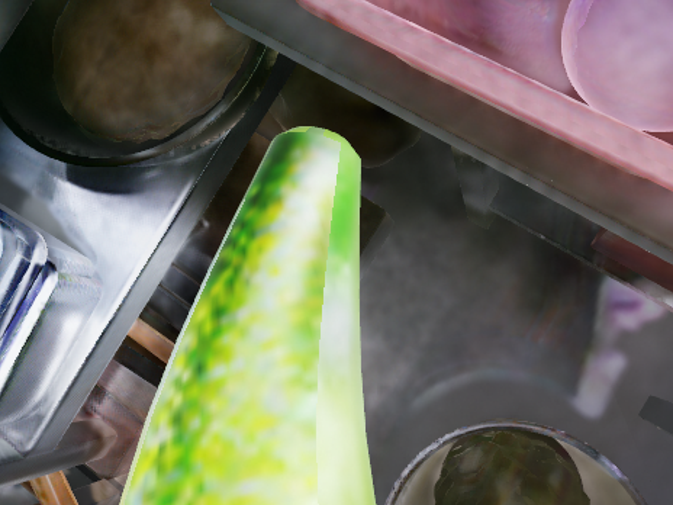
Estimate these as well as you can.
Determine the distance from the spot at pixel <415, 138> to the onion at <627, 50>.

approximately 24.4 in

How far away does the onion at <627, 50> sit from the point where this was shot?

approximately 8.4 in

Depth to the spot at pixel <358, 132>, please.

approximately 31.4 in

which one closer to camera, the spot at pixel <237, 364> or the spot at pixel <229, 116>?

the spot at pixel <237, 364>

